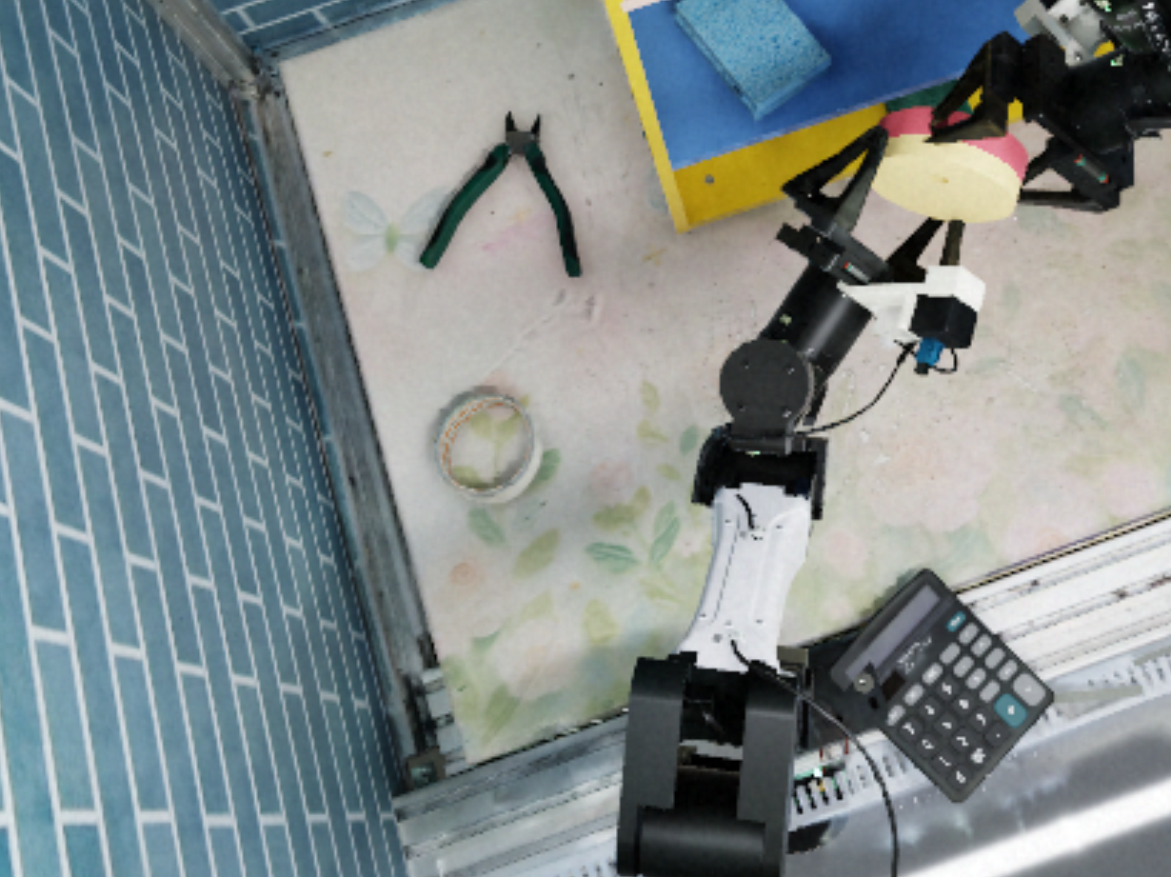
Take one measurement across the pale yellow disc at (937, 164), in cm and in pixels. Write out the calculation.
Physical size ≈ 9.2 cm
Edges: (885, 148), (1019, 191)
Size in pixels = √((1019 - 885)² + (191 - 148)²) = 141 px
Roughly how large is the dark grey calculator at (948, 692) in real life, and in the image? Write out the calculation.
Physical size ≈ 15.1 cm
Edges: (871, 615), (1008, 752)
Size in pixels = √((1008 - 871)² + (752 - 615)²) = 194 px
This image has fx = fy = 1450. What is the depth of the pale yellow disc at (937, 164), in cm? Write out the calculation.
Depth = focal length × physical size / size in pixels = 1450 × 9.2 / 141 = 94.6 cm
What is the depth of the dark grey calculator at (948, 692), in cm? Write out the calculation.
Depth = focal length × physical size / size in pixels = 1450 × 15.1 / 194 = 112.9 cm
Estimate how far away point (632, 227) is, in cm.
134.1
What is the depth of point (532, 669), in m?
1.215
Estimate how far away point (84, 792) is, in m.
0.716
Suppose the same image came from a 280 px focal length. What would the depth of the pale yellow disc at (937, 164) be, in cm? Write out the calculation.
Depth = focal length × physical size / size in pixels = 280 × 9.2 / 141 = 18.3 cm
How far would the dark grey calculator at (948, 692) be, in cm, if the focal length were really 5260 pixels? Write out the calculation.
Depth = focal length × physical size / size in pixels = 5260 × 15.1 / 194 = 409.4 cm
